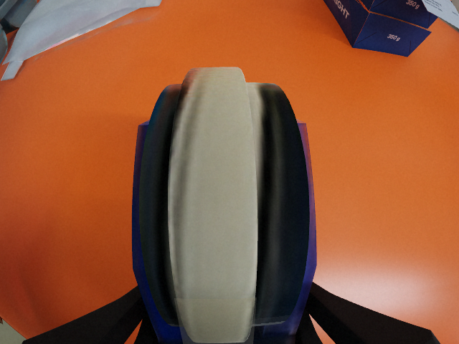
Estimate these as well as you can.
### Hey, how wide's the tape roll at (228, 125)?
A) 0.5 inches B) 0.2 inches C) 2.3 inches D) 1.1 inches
D)

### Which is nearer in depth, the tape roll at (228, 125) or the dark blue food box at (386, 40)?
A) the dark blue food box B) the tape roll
B)

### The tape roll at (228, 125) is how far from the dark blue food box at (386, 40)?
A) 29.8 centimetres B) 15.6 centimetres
A)

